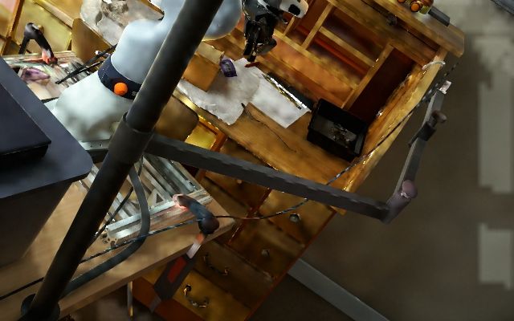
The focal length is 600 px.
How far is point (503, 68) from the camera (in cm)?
188.8
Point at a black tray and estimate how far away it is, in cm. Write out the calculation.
Position in the image: (328, 111)
Edge pixels: (310, 117), (363, 144)
Size in pixels = √((363 − 310)² + (144 − 117)²) = 59 px
Actual size ≈ 17.4 cm
Distance from the camera = focal length × actual size / size in pixels = 600 × 17.4 / 59 = 176.9 cm
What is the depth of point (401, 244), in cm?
227.0
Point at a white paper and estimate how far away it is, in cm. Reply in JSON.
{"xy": [264, 97], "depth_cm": 180.5}
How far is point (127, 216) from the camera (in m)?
1.103
